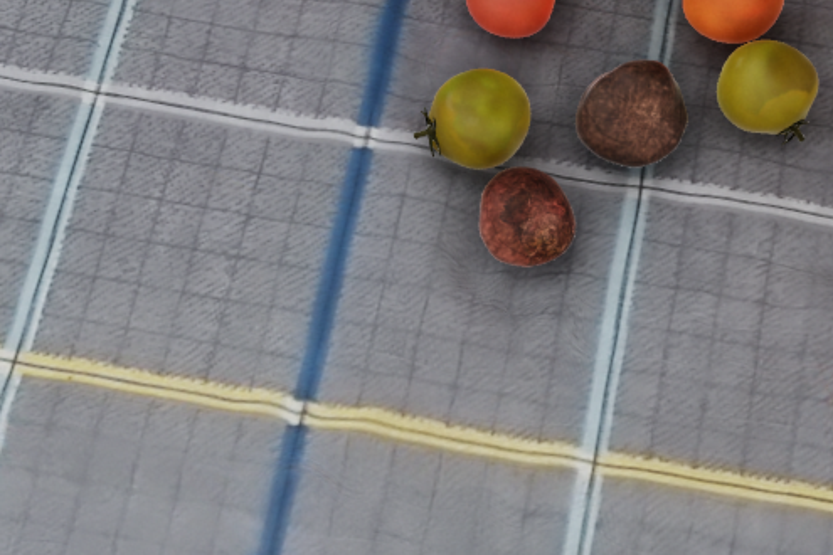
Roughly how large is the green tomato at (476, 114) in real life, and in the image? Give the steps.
Actual size ~ 3.7 cm
Edges: (459, 164), (492, 69)
Size in the image = sqrt((492 - 459)**2 + (164 - 69)**2) = 101 px
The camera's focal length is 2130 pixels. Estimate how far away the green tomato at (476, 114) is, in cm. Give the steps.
Distance = focal length * actual size / size in the image = 2130 * 3.7 / 101 = 78.0 cm
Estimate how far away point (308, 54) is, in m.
0.820
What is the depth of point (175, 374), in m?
0.764
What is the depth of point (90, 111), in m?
0.809
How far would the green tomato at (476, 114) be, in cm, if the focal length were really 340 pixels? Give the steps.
Distance = focal length * actual size / size in the image = 340 * 3.7 / 101 = 12.5 cm
